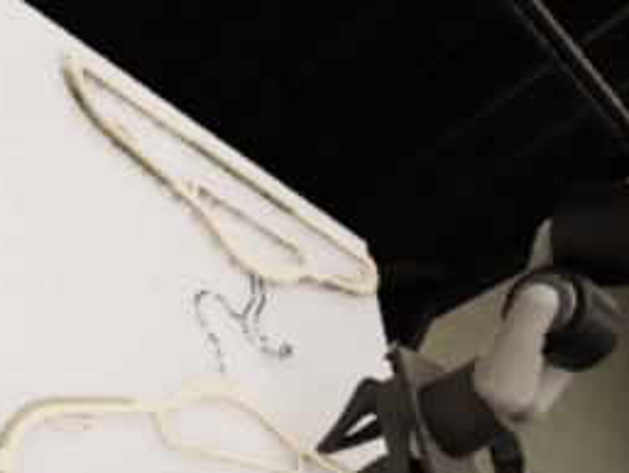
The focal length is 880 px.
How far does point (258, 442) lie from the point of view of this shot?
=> 66.9 cm
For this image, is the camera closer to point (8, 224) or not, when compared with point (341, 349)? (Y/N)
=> Y
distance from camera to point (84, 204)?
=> 65.4 cm
